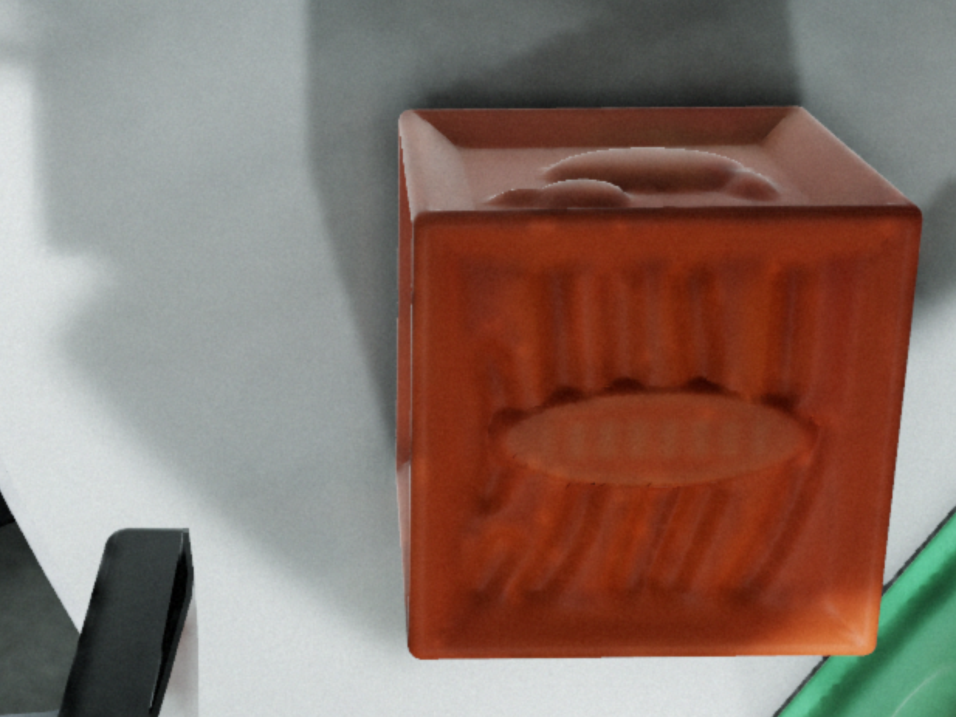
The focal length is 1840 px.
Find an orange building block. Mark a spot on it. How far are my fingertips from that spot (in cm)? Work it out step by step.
Where the fingertips would meet: at (670, 552), depth ~ 16.9 cm
Orange building block: at (608, 482), depth ~ 20.6 cm
Forward = object depth - fingertip depth = 20.6 - 16.9 = 3.7 cm
Right of the fingertips ~ 0.1 cm
Down from the fingertips ~ -0.4 cm
Total distance = sqrt(forward**2 + right**2 + down**2) = sqrt(3.7**2 + 0.1**2 + (-0.4)**2) = 3.7 cm
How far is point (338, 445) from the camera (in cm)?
26.2
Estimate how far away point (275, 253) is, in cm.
25.3
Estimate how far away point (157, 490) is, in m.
0.27
